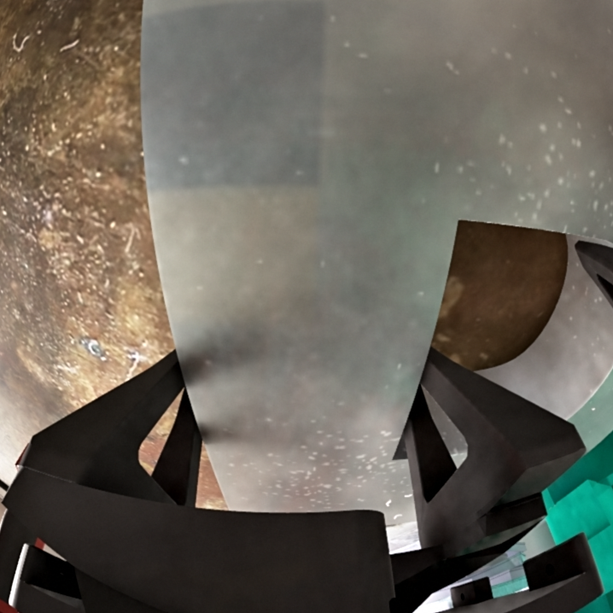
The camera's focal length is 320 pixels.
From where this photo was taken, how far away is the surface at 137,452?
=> About 6.2 centimetres
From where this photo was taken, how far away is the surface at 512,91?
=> About 4.9 centimetres
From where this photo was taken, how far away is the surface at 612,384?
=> About 9.9 centimetres
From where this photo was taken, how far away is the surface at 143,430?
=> About 6.6 centimetres
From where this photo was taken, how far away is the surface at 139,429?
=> About 6.4 centimetres
